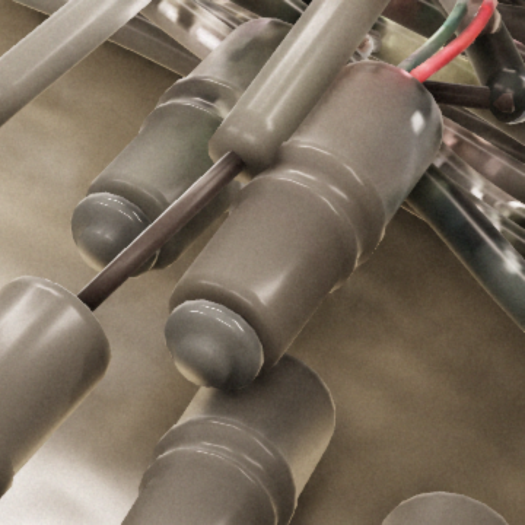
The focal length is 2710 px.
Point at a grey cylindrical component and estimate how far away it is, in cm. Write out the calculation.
Position in the image: (340, 140)
Opposite edges: (285, 141), (384, 225)
Size in pixels = sqrt((384 - 285)^2 + (225 - 141)^2) = 130 px
True size ≈ 2.1 cm
Depth = focal length * true size / size in pixels = 2710 * 2.1 / 130 = 43.8 cm
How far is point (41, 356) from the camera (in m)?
0.418
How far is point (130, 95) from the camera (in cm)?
54.3
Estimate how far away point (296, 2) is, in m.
0.516
